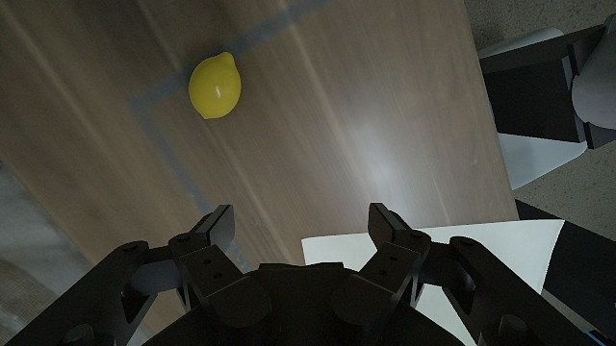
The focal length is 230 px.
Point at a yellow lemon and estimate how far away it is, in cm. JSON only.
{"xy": [219, 81], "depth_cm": 28.1}
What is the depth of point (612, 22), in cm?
30.9
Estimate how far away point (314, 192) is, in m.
0.384
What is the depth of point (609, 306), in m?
0.467
